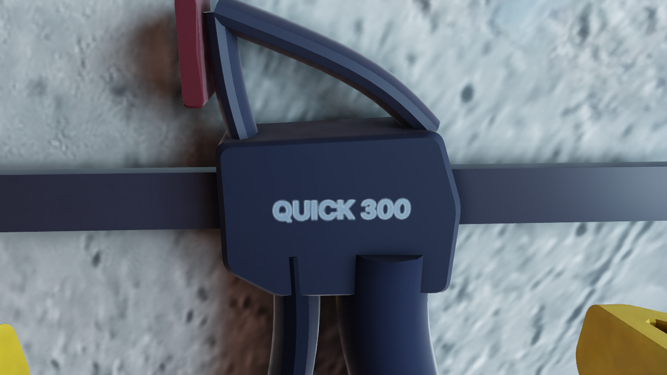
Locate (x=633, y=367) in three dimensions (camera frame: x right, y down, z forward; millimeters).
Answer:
(44, 26, 83)

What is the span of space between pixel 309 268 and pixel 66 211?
7.8 cm

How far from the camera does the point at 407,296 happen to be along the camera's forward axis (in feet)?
0.58

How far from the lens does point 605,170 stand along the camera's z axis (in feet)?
0.59

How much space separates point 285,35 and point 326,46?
12 mm

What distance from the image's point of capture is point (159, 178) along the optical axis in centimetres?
17.5

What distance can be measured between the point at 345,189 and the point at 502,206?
5.4 cm

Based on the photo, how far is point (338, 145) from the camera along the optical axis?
16.4 cm

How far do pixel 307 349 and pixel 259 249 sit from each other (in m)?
0.04

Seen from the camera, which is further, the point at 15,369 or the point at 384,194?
the point at 384,194

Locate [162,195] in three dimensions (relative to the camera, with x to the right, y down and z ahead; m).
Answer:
(-0.053, 0.003, 0.177)

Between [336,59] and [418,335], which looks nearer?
[336,59]

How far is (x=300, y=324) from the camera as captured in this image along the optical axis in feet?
0.60

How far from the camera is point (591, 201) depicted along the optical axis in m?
0.18

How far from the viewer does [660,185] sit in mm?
184

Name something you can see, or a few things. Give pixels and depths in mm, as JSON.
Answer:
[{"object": "black bar clamp", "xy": [359, 185], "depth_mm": 168}]

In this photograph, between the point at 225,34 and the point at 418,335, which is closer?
the point at 225,34

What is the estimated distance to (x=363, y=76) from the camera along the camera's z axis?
0.16m
